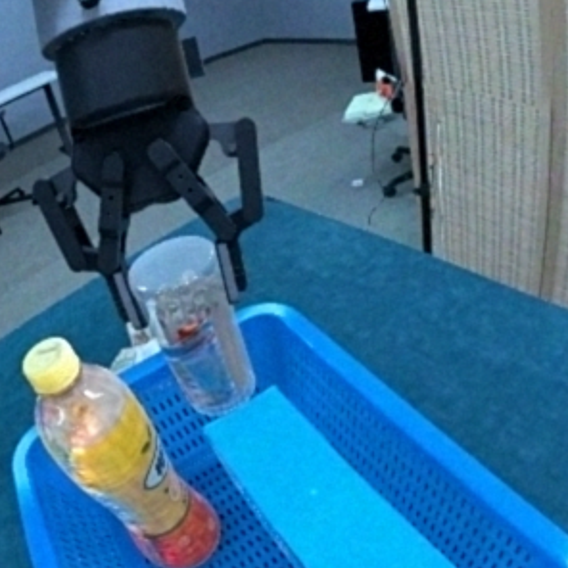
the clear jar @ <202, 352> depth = 29cm
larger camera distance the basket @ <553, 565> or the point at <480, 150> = the point at <480, 150>
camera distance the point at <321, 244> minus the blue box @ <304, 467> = 42cm
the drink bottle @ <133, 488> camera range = 28cm
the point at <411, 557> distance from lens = 20cm
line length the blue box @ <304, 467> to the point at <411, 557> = 8cm
